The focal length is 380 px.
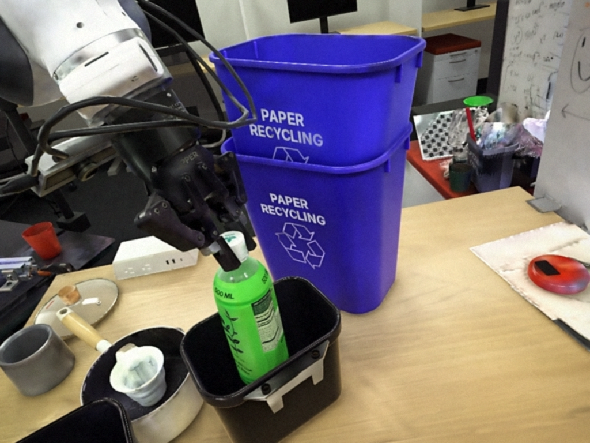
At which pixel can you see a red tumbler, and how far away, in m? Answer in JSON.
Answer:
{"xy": [46, 249], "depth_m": 1.043}

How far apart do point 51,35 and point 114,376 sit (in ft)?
1.51

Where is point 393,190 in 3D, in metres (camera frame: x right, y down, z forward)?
(0.152, -0.048, 0.590)

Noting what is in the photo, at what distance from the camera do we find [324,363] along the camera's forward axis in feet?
1.58

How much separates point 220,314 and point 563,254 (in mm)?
667

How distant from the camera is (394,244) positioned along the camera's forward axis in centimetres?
67.2

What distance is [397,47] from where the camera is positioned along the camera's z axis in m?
0.57

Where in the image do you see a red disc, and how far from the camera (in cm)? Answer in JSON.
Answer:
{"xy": [577, 278], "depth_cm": 65.2}

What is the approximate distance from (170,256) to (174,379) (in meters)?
0.30

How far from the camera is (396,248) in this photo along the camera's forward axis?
692 millimetres

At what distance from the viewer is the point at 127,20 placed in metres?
0.32

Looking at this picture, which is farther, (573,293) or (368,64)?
(573,293)

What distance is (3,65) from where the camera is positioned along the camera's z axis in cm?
32.6

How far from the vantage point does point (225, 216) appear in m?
0.40

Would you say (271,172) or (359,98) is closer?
(359,98)

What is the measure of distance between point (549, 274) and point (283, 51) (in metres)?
0.60

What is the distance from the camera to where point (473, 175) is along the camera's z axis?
1290 millimetres

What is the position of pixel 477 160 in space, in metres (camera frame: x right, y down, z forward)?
(0.583, -0.196, 1.229)

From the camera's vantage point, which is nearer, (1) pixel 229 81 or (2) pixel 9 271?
(1) pixel 229 81
